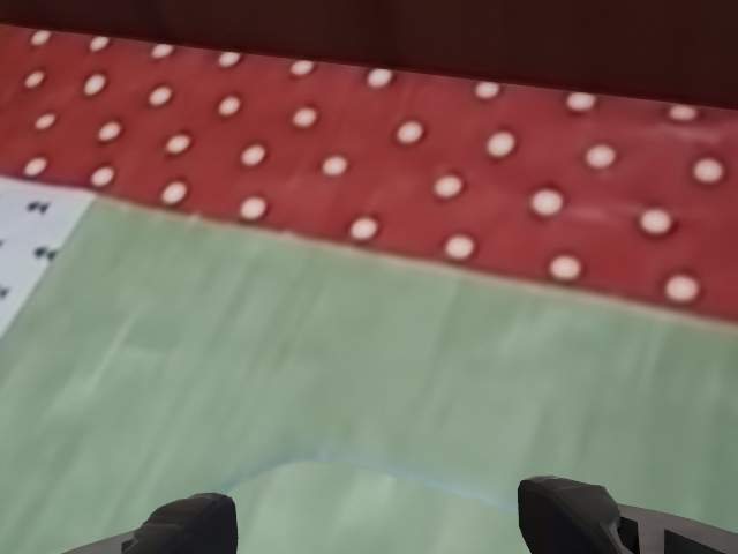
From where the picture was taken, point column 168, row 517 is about 10 cm away.
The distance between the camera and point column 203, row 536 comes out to 10 cm.
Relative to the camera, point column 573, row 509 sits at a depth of 10 cm.
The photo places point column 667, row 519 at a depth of 9 cm.
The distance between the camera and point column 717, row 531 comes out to 9 cm.
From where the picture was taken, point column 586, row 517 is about 9 cm away.
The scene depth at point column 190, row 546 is 10 cm.
